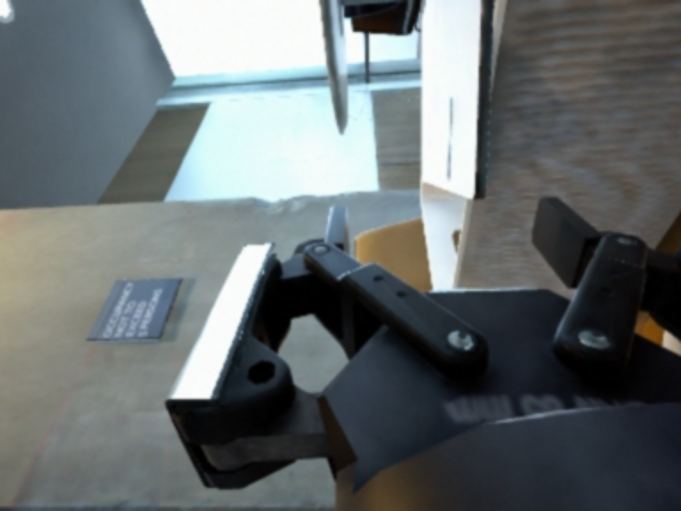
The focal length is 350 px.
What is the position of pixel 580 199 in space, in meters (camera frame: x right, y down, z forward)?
(0.169, -0.039, 0.242)

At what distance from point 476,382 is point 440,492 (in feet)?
0.114

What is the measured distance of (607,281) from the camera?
3.23 inches

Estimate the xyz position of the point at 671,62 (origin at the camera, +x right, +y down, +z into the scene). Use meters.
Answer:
(0.176, -0.102, 0.182)

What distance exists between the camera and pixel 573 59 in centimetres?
18.2

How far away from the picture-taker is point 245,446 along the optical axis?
0.071 meters

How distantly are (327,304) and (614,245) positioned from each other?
3.55 inches

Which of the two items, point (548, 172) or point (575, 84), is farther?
point (548, 172)

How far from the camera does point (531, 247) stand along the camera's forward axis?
0.901 feet

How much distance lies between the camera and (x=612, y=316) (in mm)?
72

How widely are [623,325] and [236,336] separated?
8.1 centimetres

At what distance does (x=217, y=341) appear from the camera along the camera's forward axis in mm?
76

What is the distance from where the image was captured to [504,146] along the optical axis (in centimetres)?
21.6

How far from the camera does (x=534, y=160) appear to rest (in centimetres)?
22.1

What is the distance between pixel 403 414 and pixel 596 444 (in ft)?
0.115

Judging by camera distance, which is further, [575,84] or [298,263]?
[575,84]

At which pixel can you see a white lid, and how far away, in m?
(458,86), 0.230 m

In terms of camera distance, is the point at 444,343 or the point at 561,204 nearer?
the point at 444,343
